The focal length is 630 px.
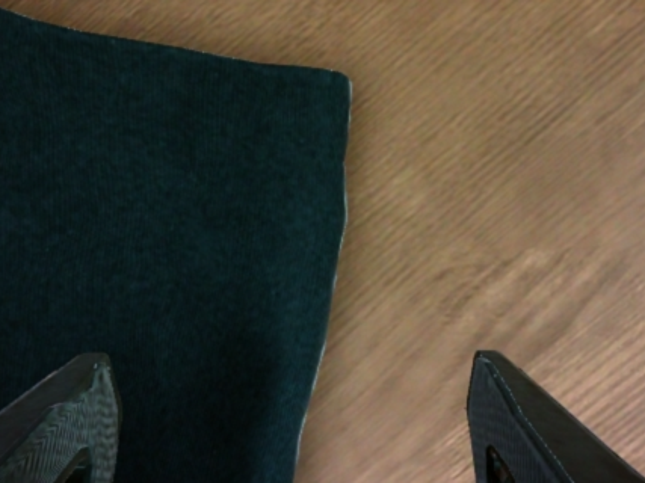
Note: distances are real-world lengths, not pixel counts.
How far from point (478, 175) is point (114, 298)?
9.7 cm

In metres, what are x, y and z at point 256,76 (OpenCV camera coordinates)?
(-0.017, -0.041, 0.156)

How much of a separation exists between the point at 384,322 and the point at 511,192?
0.151ft

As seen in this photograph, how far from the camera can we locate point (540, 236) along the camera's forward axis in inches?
6.13

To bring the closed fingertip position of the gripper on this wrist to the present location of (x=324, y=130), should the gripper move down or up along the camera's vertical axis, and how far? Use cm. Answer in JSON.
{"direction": "up", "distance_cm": 4.9}

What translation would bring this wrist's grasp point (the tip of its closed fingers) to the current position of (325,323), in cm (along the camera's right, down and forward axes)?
(0.5, -0.2, 5.8)

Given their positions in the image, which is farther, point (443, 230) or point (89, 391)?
point (443, 230)

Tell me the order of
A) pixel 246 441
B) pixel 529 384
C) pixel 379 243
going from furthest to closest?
pixel 379 243
pixel 246 441
pixel 529 384

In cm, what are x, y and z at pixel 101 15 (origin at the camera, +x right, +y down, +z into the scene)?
(-6.4, -6.5, 18.1)

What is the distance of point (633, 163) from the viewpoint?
0.505 feet

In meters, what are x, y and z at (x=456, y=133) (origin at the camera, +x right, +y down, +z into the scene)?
(0.035, -0.028, 0.162)

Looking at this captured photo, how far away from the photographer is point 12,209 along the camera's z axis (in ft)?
0.533

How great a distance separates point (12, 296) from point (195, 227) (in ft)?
0.167

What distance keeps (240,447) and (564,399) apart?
0.078m

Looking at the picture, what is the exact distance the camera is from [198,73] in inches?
6.30

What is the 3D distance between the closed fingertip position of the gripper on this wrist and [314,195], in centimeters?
6.5

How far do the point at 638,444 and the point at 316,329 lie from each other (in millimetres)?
81

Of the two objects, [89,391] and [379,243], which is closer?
[89,391]

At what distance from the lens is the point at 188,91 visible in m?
0.159

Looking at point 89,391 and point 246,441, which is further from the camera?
point 246,441

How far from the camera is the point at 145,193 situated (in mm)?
158

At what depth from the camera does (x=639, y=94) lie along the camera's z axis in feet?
0.510

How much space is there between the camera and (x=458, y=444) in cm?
15.3

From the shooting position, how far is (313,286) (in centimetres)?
14.9

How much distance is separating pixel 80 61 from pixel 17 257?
0.054 metres

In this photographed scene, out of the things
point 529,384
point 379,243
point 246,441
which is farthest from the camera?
point 379,243

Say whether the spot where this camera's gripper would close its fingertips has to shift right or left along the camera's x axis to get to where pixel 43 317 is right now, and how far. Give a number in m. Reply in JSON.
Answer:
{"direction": "left", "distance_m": 0.066}
